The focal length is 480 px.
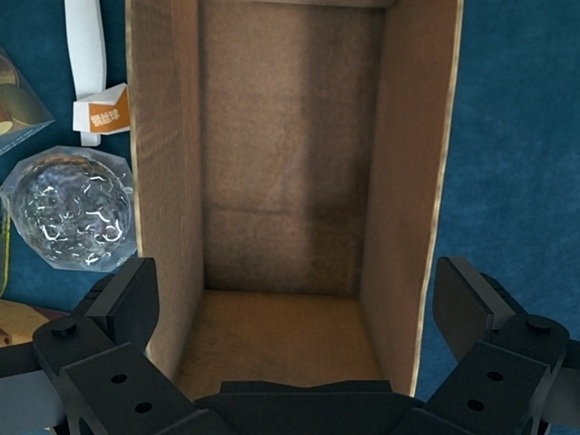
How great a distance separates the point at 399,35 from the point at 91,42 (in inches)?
7.92

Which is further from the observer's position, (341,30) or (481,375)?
(341,30)

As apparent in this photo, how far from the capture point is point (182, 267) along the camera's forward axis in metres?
0.298

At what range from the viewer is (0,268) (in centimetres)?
38.1

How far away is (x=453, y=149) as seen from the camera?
0.364 metres

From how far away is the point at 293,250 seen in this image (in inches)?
15.14

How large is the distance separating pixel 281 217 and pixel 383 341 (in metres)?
0.125

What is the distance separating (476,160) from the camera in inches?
14.42

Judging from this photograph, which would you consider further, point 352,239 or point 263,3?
point 352,239

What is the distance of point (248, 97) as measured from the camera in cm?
34.7

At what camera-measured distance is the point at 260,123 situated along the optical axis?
35.3 centimetres

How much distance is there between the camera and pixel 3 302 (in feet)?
1.301

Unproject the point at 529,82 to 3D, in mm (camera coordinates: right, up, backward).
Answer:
(174, 97, -349)

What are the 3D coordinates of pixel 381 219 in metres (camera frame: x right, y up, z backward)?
(0.060, -0.001, -0.319)

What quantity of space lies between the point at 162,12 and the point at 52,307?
280 mm

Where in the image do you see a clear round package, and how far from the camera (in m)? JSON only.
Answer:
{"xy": [89, 214], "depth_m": 0.327}

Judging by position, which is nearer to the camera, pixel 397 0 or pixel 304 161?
pixel 397 0
